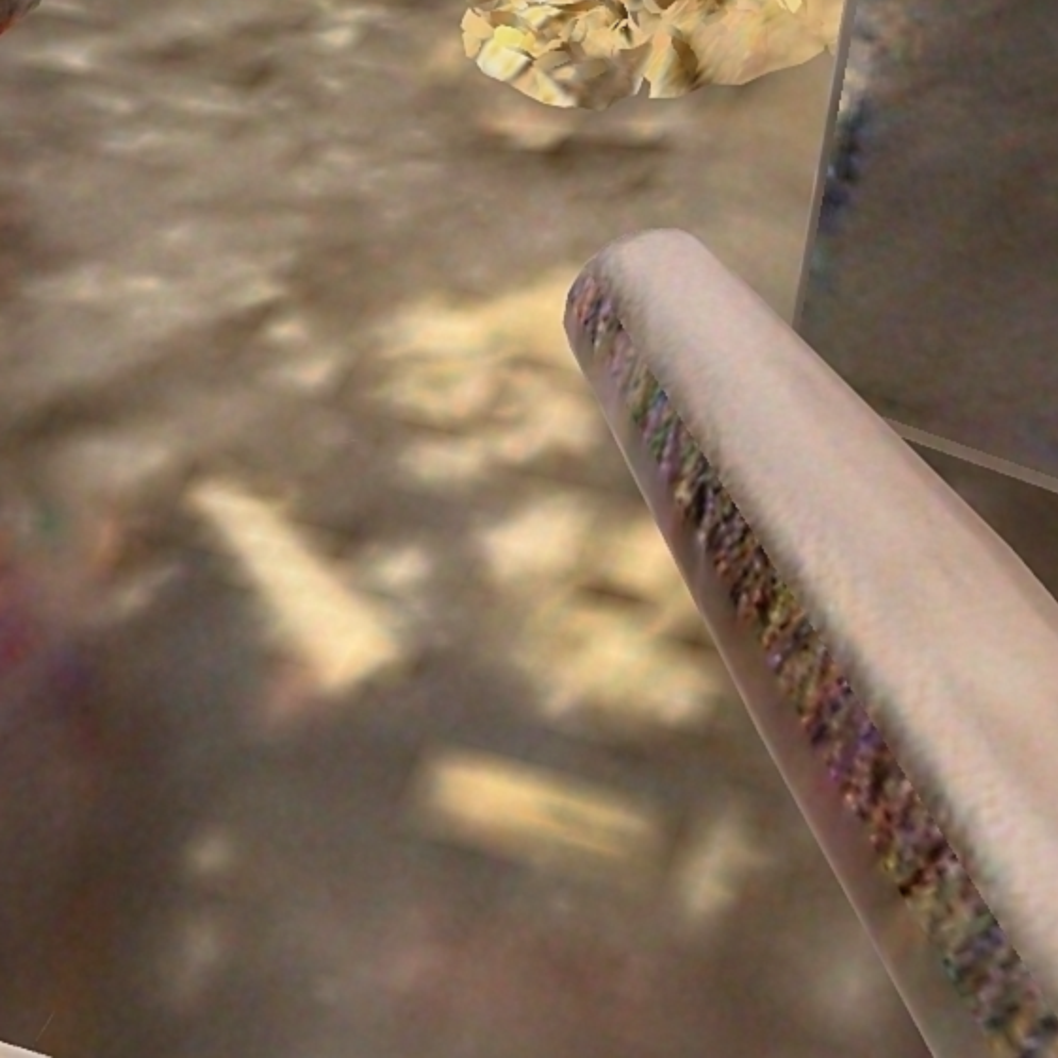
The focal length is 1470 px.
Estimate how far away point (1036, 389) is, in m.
0.258
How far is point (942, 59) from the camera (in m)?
0.228
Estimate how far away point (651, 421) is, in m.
0.253
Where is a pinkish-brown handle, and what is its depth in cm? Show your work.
Location: (938, 725)
Edges: (762, 740), (1044, 588)
Size in pixels = sqrt((1044 - 762)**2 + (740 - 588)**2) = 320 px
Actual size ~ 4.6 cm
Depth = focal length * actual size / size in pixels = 1470 * 4.6 / 320 = 21.1 cm
